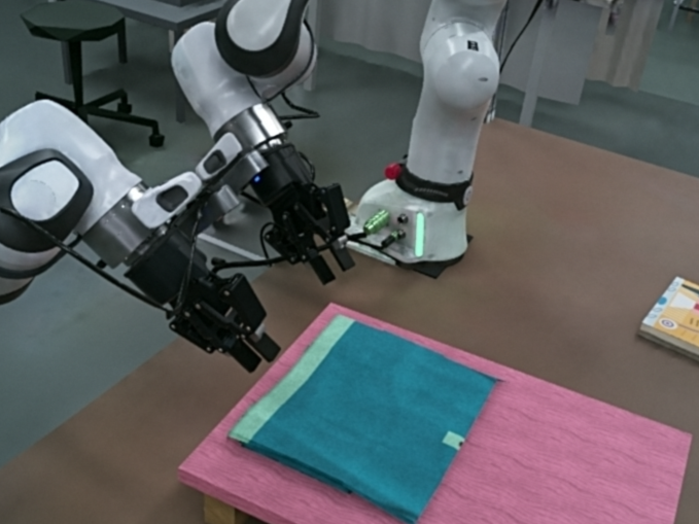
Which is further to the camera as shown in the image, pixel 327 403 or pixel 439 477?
pixel 327 403

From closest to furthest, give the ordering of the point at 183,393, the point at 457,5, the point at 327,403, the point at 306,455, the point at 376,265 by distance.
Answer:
the point at 306,455, the point at 327,403, the point at 183,393, the point at 457,5, the point at 376,265

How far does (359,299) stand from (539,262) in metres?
0.361

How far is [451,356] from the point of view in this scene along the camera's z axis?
1109 millimetres

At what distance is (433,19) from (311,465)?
0.751 m

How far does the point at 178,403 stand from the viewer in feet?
3.704

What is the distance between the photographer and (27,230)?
0.767m

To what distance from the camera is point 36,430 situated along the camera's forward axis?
2033 mm

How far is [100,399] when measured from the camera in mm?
1121

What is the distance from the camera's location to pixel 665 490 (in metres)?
0.944

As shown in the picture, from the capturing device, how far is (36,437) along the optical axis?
79.37 inches

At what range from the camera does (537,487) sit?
931mm

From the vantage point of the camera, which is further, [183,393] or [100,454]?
[183,393]

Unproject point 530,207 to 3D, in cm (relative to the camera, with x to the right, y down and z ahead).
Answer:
(36.0, -10.8, 168.2)

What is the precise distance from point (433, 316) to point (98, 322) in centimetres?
135.3

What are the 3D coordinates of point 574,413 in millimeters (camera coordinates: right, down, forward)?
(277, 186, 1038)

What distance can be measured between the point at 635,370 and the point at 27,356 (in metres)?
1.619
